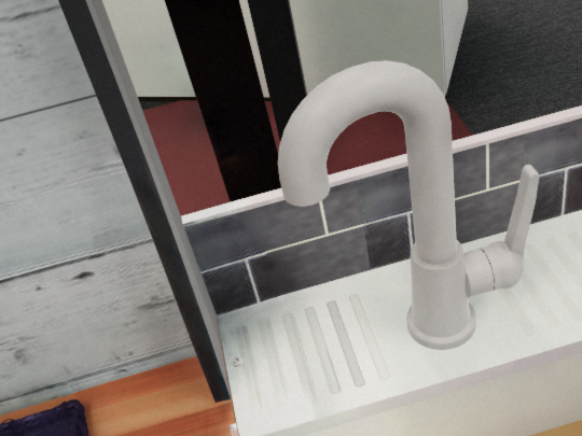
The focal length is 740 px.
Q1. Which of these two is further from the camera: the spot at pixel (573, 26), the tap lever at (500, 259)? Tell me briefly.
A1. The spot at pixel (573, 26), I'd say.

Q2. Is the tap spout at (387, 90) further away from the camera than the spot at pixel (63, 336)?
A2. No

Q3. From where this photo was taken, how far away is the spot at pixel (431, 338) (cm)? A rough figure will do. Tell me briefly.
A3. The camera is 51cm from the spot at pixel (431, 338).

Q4. Is the spot at pixel (410, 156) out past 100cm from the camera?
A4. No

